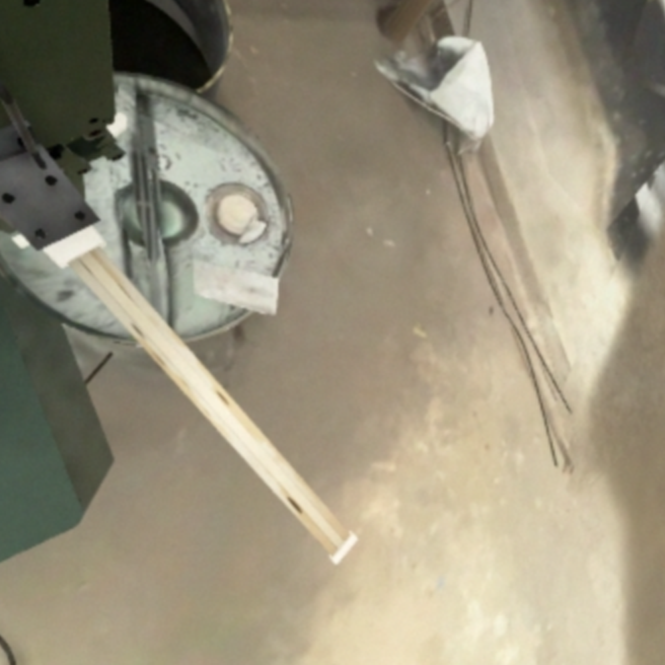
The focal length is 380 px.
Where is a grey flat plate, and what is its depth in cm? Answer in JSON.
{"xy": [265, 296], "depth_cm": 42.0}
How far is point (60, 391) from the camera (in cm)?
43.9
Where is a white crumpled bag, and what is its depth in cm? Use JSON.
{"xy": [452, 107], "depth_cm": 97.7}
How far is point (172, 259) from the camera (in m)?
0.402
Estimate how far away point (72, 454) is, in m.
0.398
